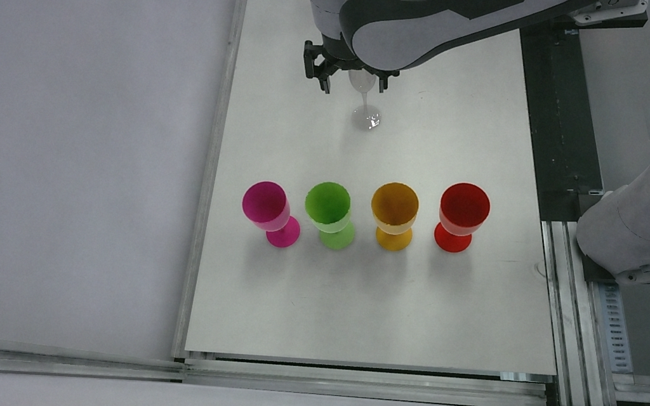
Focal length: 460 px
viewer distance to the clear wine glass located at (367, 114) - 106.0 cm.
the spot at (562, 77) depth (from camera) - 105.6 cm.
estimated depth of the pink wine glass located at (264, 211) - 92.9 cm.
